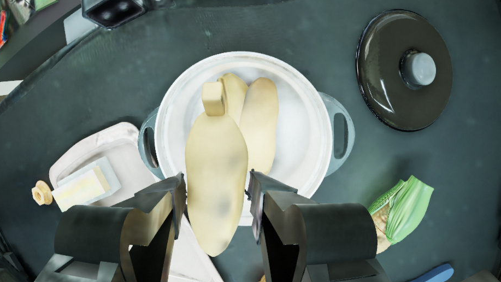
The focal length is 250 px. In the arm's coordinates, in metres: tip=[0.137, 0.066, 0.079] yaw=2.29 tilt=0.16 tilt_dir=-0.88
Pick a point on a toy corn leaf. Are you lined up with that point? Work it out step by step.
Toy corn leaf: pixel (376, 206)
Where the gripper would land: (230, 153)
Error right in the image ≈ 0.130 m
Error up in the image ≈ -0.044 m
Image right, in the arm's axes = (cos(yaw), sin(yaw)) = (cos(2.29), sin(2.29)) = (-0.659, 0.752)
Image up, in the arm's axes = (-sin(yaw), cos(yaw)) = (-0.752, -0.659)
Move = error right × image right + error up × image up = 0.130 × (-0.659, 0.752) + (-0.044) × (-0.752, -0.659) = (-0.053, 0.127) m
Target = tip + move = (0.137, 0.066) + (-0.053, 0.127) = (0.084, 0.193) m
Distance to move = √((-0.053)² + 0.127²) = 0.138 m
Lined up (within 0.02 m)? 0.138 ≥ 0.02, so no
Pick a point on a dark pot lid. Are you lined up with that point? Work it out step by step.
Dark pot lid: pixel (393, 48)
Where the gripper would land: (230, 153)
Error right in the image ≈ 0.136 m
Error up in the image ≈ 0.091 m
Image right, in the arm's axes = (cos(yaw), sin(yaw)) = (cos(2.29), sin(2.29)) = (-0.659, 0.752)
Image up, in the arm's axes = (-sin(yaw), cos(yaw)) = (-0.752, -0.659)
Move = error right × image right + error up × image up = 0.136 × (-0.659, 0.752) + 0.091 × (-0.752, -0.659) = (-0.158, 0.042) m
Target = tip + move = (0.137, 0.066) + (-0.158, 0.042) = (-0.021, 0.108) m
Distance to move = √((-0.158)² + 0.042²) = 0.163 m
Lined up (within 0.02 m)? 0.163 ≥ 0.02, so no
